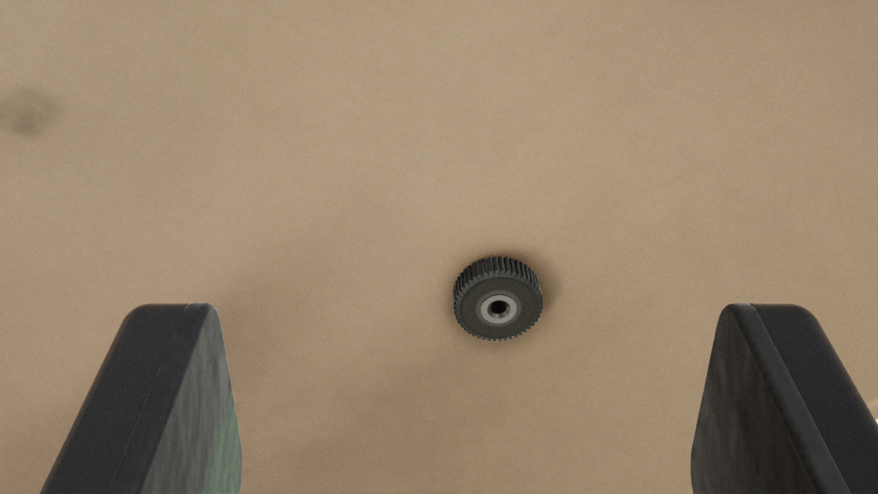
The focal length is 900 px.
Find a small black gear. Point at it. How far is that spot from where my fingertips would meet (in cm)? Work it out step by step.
Where the fingertips would meet: pixel (466, 374), depth ≈ 8.3 cm
Small black gear: pixel (488, 289), depth ≈ 20.4 cm
Forward = object depth − fingertip depth = 20.4 − 8.3 = 12.1 cm
Right of the fingertips ≈ 0.9 cm
Down from the fingertips ≈ -0.2 cm
Straight-line distance = √(forward² + right² + down²) = √(12.1² + 0.9² + (-0.2)²) = 12.1 cm
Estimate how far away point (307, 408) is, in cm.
23.4
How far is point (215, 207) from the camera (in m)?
0.20
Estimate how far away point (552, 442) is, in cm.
24.1
